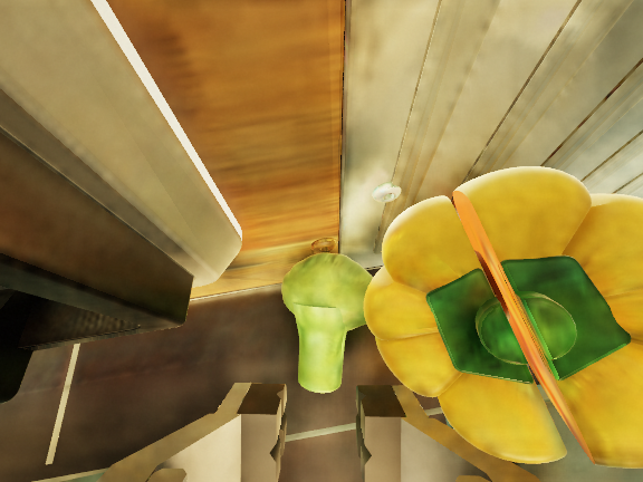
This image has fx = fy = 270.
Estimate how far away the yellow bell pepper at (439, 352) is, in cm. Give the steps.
Actual size: about 2.0 cm
Edges: (393, 373), (508, 322)
Apparent size = sqrt((508 - 393)^2 + (373 - 322)^2) = 126 px
Distance from the camera = focal length * actual size / apparent size = 270 * 2.0 / 126 = 4.3 cm
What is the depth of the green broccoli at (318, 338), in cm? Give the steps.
Actual size: about 4.0 cm
Edges: (311, 390), (331, 253)
Apparent size = sqrt((331 - 311)^2 + (390 - 253)^2) = 138 px
Distance from the camera = focal length * actual size / apparent size = 270 * 4.0 / 138 = 7.8 cm
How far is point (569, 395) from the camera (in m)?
0.038
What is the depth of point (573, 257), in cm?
3.7
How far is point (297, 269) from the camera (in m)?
0.083
